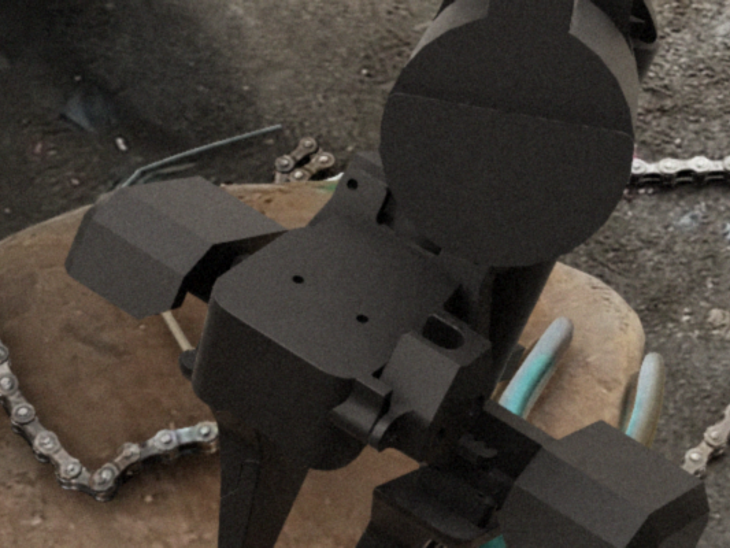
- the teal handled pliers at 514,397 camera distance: 75.2 cm
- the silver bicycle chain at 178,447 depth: 73.8 cm
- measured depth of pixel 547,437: 62.9 cm
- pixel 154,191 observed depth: 66.1 cm
